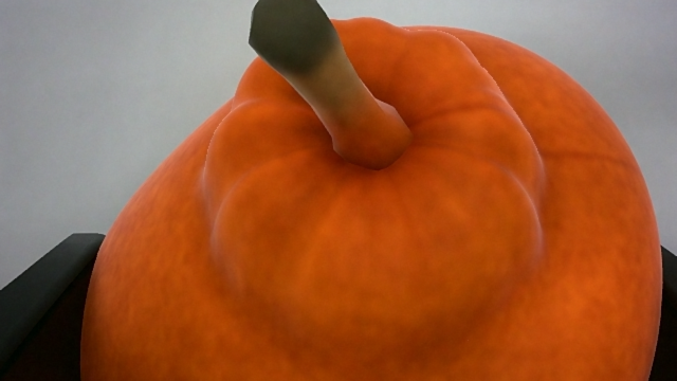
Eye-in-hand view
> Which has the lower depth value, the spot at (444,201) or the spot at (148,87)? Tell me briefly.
The spot at (444,201) is the nearer one.
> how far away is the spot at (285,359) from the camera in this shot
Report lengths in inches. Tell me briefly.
Around 3.3 in.
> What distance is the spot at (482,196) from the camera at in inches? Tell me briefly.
It's about 2.9 in away.
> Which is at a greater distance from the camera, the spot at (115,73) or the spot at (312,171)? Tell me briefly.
That's the spot at (115,73).
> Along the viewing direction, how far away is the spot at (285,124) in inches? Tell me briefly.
Depth: 3.0 in.
